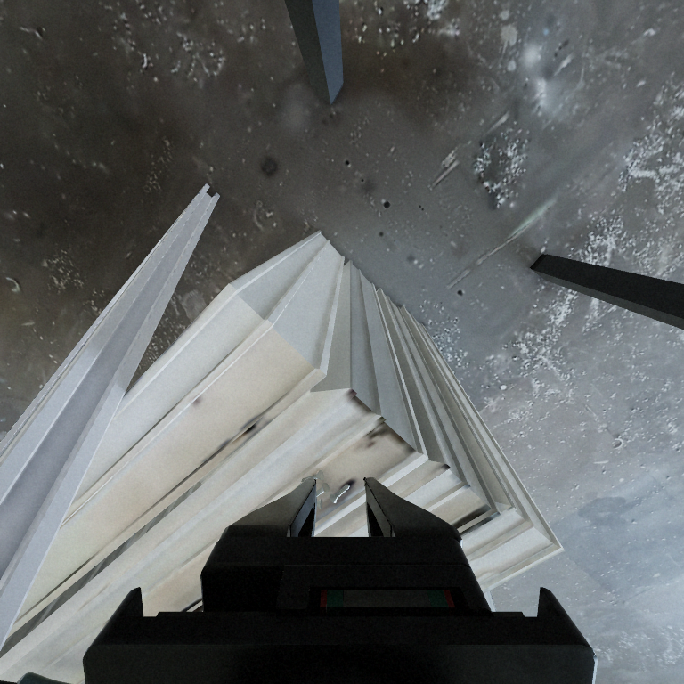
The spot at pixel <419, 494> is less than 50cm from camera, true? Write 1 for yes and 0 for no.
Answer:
1
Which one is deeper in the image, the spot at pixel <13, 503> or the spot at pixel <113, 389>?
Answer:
The spot at pixel <113, 389>.
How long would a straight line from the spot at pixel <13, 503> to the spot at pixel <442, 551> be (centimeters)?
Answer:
20.6cm.
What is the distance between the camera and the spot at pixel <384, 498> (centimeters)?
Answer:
12.4cm.
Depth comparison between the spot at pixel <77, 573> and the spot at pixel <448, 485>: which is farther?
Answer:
The spot at pixel <77, 573>.
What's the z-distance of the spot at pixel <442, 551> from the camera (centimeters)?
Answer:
8.2cm.
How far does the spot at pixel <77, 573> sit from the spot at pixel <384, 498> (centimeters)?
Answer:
37.0cm.
